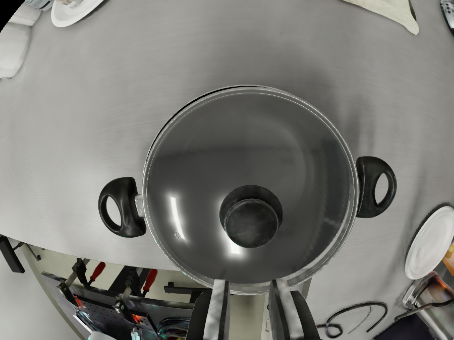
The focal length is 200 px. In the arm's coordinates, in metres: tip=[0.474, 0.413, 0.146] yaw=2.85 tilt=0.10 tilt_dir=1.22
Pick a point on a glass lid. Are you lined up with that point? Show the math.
Glass lid: at (269, 187)
Spot straight below the gripper: (246, 222)
Gap right in the picture ≈ 0.020 m
Gap up in the picture ≈ 0.021 m
Picture right, in the arm's axes = (cos(yaw), sin(yaw)) = (cos(2.85), sin(2.85)) = (-0.958, 0.287)
Picture up, in the arm's axes = (-sin(yaw), cos(yaw)) = (-0.287, -0.958)
Move = gap right × picture right + gap up × picture up = 0.020 × (-0.958, 0.287) + 0.021 × (-0.287, -0.958) = (-0.025, -0.014) m
Goal = tip + move = (0.474, 0.413) + (-0.025, -0.014) = (0.449, 0.399) m
Distance to move = √((-0.025)² + (-0.014)²) = 0.029 m
Lined up (within 0.02 m)? 0.029 ≥ 0.02, so no
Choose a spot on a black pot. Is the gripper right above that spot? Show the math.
Black pot: at (131, 208)
Spot straight below the gripper: (246, 222)
Gap right in the picture ≈ -0.138 m
Gap up in the picture ≈ -0.014 m (measured in the arm's xy plane; from this camera angle, the point appears above the landing spot)
Picture right, in the arm's axes = (cos(yaw), sin(yaw)) = (cos(2.85), sin(2.85)) = (-0.958, 0.287)
Picture up, in the arm's axes = (-sin(yaw), cos(yaw)) = (-0.287, -0.958)
Move = gap right × picture right + gap up × picture up = -0.138 × (-0.958, 0.287) + (-0.014) × (-0.287, -0.958) = (0.136, -0.026) m
Goal = tip + move = (0.474, 0.413) + (0.136, -0.026) = (0.610, 0.387) m
Distance to move = √(0.136² + (-0.026)²) = 0.138 m
Lined up (within 0.02 m)? 0.138 ≥ 0.02, so no
